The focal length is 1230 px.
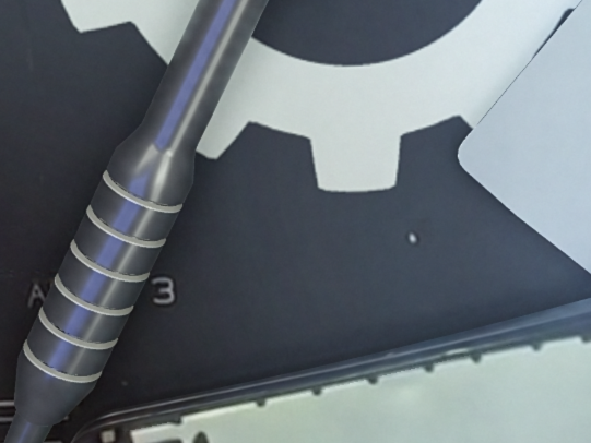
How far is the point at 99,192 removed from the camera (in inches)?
7.13

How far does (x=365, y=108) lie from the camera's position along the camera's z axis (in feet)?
0.611

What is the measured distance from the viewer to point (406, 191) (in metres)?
0.189

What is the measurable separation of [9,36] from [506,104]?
0.245 ft

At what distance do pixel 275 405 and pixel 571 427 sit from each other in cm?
4.5

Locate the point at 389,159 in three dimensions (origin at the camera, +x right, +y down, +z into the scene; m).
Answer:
(0.014, -0.009, 0.188)

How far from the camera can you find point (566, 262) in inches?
7.49

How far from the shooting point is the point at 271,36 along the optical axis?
0.184 m

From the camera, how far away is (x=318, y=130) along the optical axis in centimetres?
18.8

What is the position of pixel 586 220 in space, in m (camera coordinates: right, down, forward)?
(0.044, 0.000, 0.186)

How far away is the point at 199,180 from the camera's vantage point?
7.52 inches

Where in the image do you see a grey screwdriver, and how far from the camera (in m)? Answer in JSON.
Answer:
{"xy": [201, 67], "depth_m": 0.173}

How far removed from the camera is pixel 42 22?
0.187 m

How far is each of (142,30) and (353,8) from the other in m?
0.032
